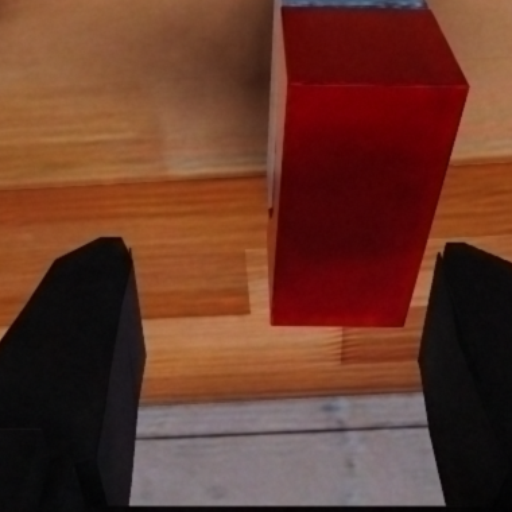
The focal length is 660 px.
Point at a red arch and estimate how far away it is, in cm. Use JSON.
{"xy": [372, 200], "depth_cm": 12.2}
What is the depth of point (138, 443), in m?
0.250
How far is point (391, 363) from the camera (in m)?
0.247
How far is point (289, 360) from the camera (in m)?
0.245
